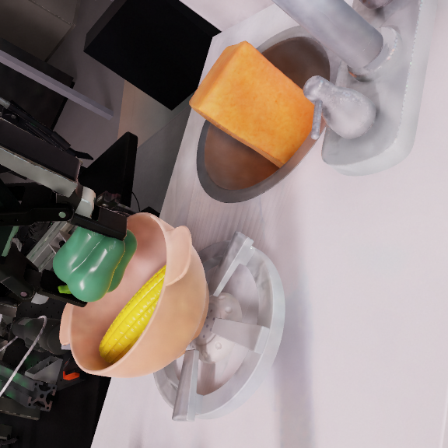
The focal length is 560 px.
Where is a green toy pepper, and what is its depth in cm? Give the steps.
Position in the image: (75, 264)
Endpoints: (62, 245), (123, 275)
Apparent span = √((123 - 62)² + (275 - 245)²) = 68 px
True span ≈ 4.8 cm
Depth = focal length · true span / apparent span = 560 · 4.8 / 68 = 39.5 cm
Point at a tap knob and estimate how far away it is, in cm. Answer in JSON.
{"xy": [355, 113], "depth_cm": 33.6}
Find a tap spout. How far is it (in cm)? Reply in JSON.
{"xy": [366, 43], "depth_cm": 25.8}
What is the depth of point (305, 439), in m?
0.319
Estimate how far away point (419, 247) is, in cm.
30.7
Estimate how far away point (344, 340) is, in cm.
32.3
